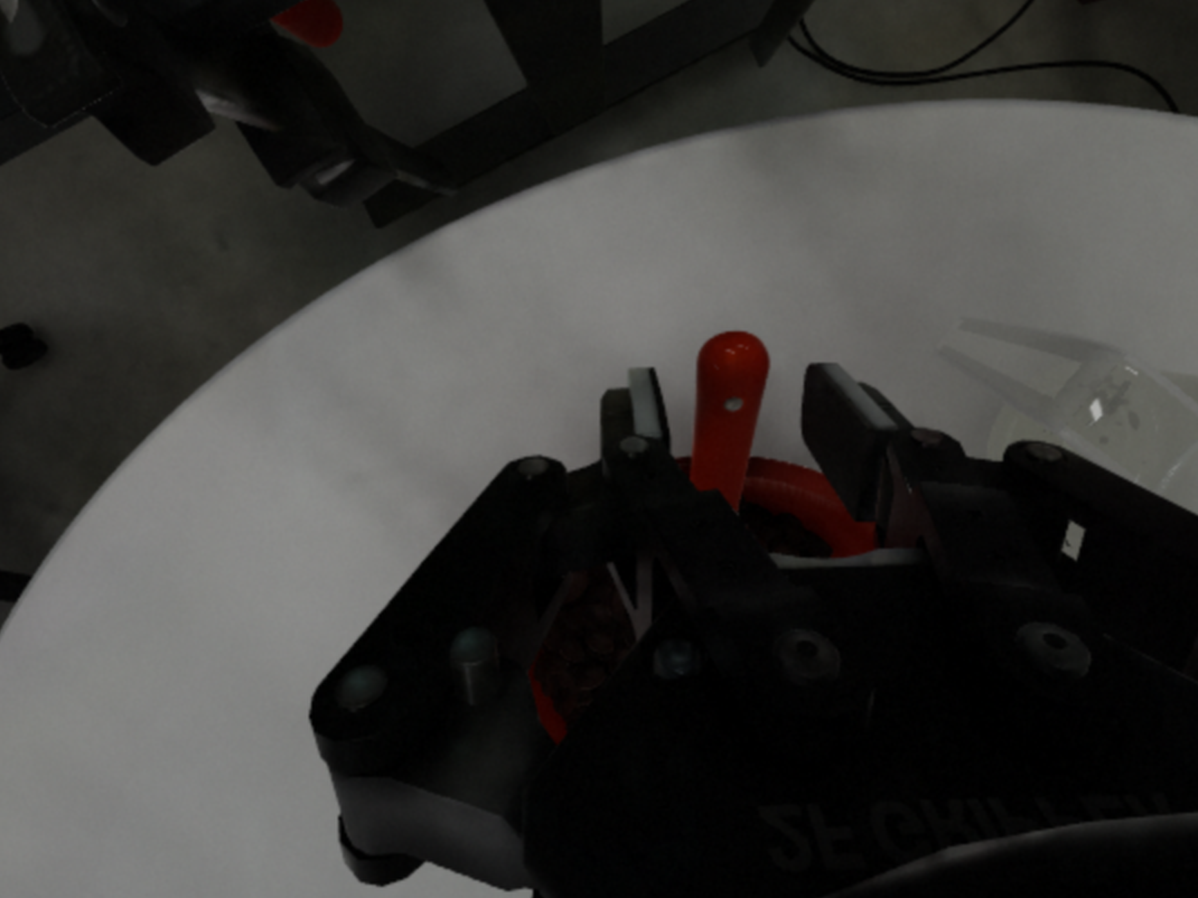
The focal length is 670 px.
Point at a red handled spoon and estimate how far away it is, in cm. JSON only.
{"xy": [719, 446], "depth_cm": 17.5}
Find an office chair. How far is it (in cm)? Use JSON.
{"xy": [23, 341], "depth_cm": 95.5}
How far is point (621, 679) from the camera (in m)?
0.078
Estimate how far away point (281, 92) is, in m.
0.182
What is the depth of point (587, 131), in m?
0.947
